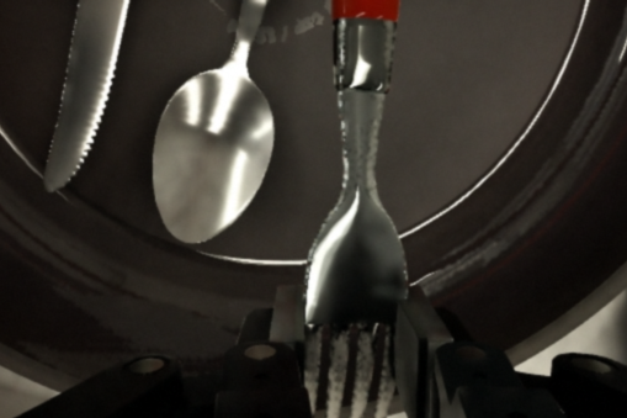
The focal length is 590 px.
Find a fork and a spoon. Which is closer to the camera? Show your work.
Fork: pixel (373, 266), depth ≈ 12.9 cm
Spoon: pixel (190, 155), depth ≈ 21.6 cm
Comparison: 12.9 < 21.6
Closer: fork
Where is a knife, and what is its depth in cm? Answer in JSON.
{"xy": [94, 64], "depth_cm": 20.8}
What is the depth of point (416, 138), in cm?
22.8
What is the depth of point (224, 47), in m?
0.212
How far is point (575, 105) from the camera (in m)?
0.224
